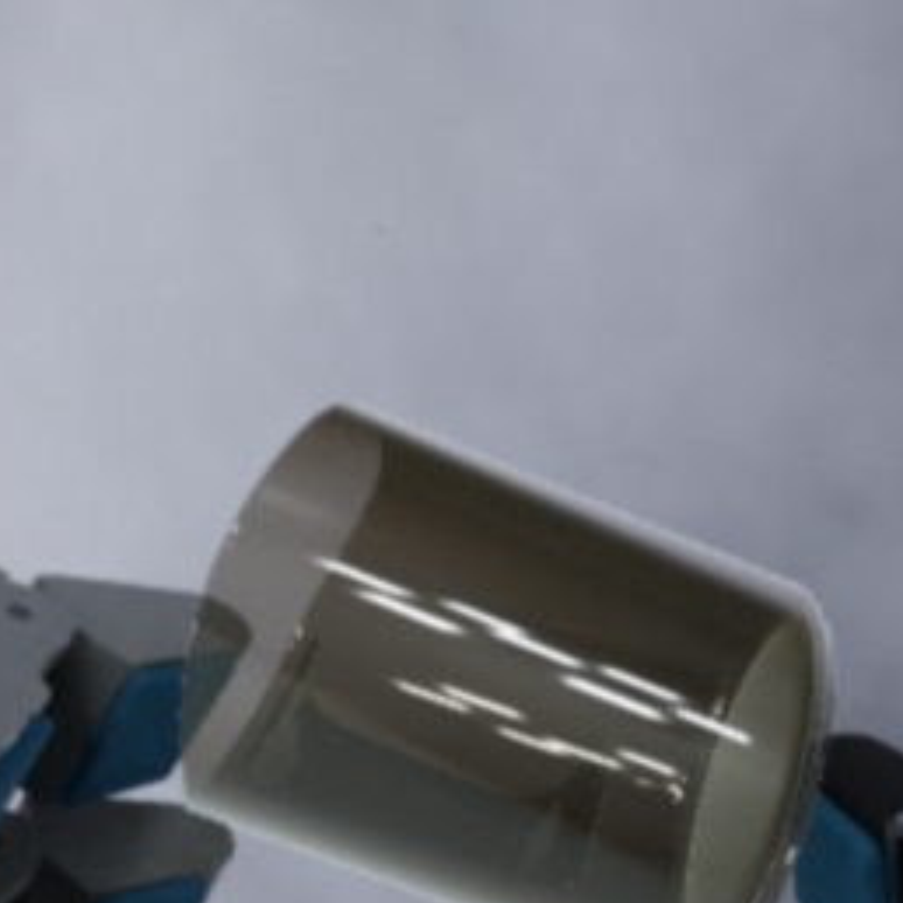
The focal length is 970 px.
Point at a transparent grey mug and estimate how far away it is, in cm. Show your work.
Pixel: (526, 677)
Opposite edges: (207, 582), (811, 805)
Size in pixels = sqrt((811 - 207)^2 + (805 - 582)^2) = 644 px
Physical size ≈ 8.5 cm
Distance = focal length * physical size / size in pixels = 970 * 8.5 / 644 = 12.8 cm
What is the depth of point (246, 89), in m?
0.231
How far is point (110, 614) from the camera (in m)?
0.135
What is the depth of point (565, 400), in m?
0.227
